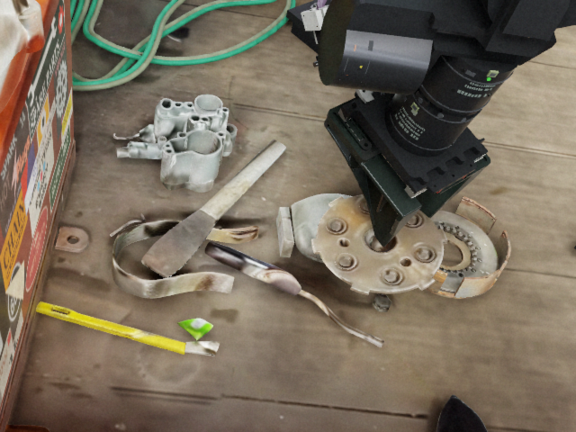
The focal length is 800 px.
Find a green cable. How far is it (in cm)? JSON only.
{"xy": [141, 64], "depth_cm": 91.3}
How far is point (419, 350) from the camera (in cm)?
73.6
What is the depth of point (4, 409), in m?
0.600
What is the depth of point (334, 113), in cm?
61.7
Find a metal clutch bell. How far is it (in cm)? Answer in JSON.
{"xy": [467, 292], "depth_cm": 77.6}
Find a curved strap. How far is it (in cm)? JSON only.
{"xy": [197, 280], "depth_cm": 72.2}
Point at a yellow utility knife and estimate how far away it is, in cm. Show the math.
Pixel: (206, 346)
Edge pixels: (36, 310), (216, 351)
Apparent size = √((216 − 36)² + (351 − 310)²) = 185 px
Actual size ≈ 15.9 cm
Distance = focal length × actual size / apparent size = 800 × 15.9 / 185 = 68.8 cm
